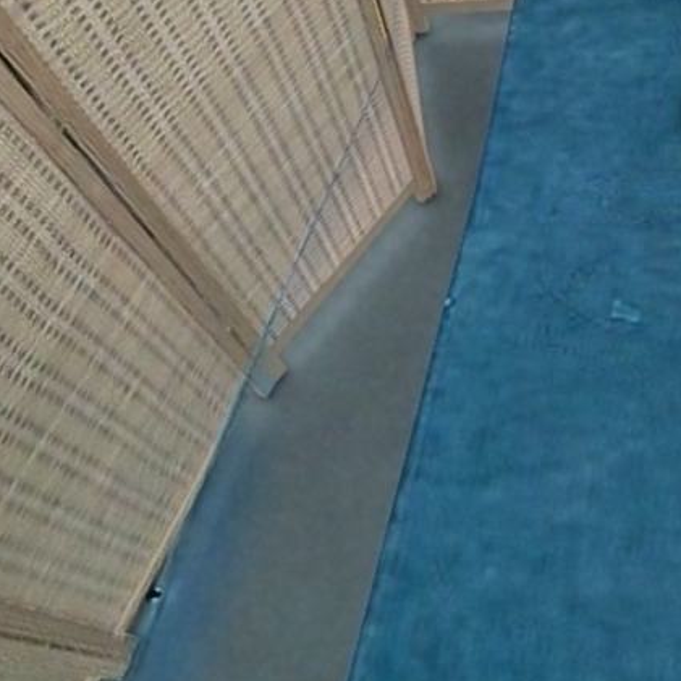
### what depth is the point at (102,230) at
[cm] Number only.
95

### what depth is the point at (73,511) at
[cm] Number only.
104

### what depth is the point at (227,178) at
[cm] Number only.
107

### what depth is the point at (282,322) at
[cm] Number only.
133

